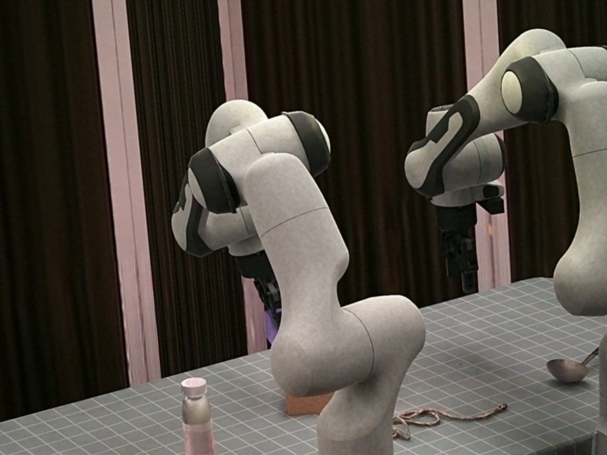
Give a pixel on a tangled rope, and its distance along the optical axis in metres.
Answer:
[414,414], 3.615 metres

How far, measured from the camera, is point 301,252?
299.5cm

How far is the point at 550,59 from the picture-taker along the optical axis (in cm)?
328.7

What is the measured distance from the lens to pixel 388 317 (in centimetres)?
301.2

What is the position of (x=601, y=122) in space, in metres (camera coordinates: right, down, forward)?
(0.454, -0.160, 3.202)

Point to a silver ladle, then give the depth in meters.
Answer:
[559,369], 3.697 meters

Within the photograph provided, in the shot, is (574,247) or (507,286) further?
(507,286)

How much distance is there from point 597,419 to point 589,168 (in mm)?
551

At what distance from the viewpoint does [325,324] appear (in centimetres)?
295.5

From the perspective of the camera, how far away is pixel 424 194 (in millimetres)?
3650

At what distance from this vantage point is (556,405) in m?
3.64

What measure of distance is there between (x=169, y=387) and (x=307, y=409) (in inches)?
12.01

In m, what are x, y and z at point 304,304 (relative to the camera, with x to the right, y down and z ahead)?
(0.002, 0.109, 2.973)

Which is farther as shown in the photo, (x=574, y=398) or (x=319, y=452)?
(x=574, y=398)

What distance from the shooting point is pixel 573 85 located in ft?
10.71

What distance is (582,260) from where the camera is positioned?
3.18m

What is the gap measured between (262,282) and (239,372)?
30.2 centimetres

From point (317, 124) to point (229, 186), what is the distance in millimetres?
165
